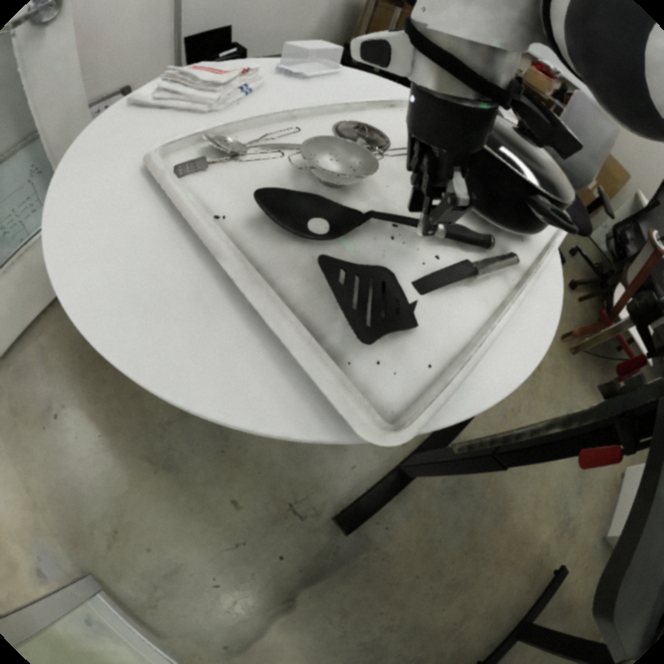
Distance from camera to the black utensil at (286, 201): does it exceed 10 centimetres? Write 1 for yes and 0 for no. Answer: 1
Distance from camera to the black pot at (519, 210): does it exceed 15 centimetres? Write 1 for yes and 0 for no. Answer: 1
Distance from camera to the clear butter dish cover at (309, 59): does it exceed 120 centimetres? Write 1 for yes and 0 for no. Answer: 0
